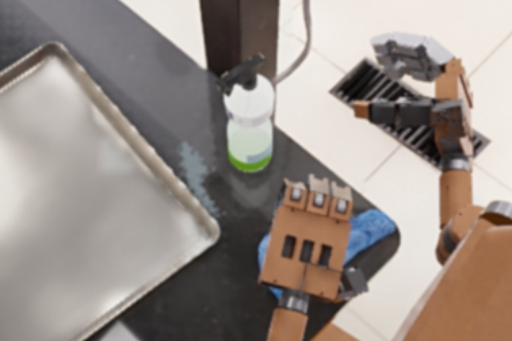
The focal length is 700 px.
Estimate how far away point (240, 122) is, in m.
1.148
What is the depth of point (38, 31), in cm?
148.5
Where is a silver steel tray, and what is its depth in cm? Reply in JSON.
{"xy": [31, 173], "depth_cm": 135.5}
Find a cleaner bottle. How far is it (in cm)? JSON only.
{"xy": [251, 138], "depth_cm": 120.2}
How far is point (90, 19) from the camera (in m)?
1.484
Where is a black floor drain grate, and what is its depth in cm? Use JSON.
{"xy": [348, 76], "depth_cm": 229.0}
